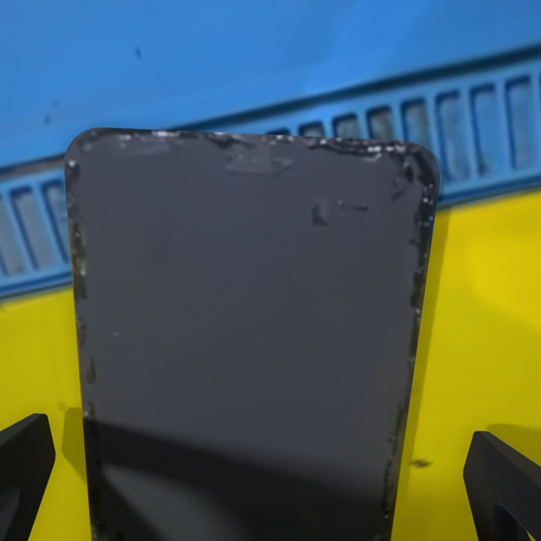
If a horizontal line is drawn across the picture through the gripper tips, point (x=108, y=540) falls below it.
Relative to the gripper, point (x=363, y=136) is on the right.
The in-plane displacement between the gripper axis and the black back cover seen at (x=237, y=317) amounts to 0 cm to the left and 3 cm up.
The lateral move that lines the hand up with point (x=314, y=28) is 1 cm to the right.
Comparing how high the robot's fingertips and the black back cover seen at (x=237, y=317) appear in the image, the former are lower.
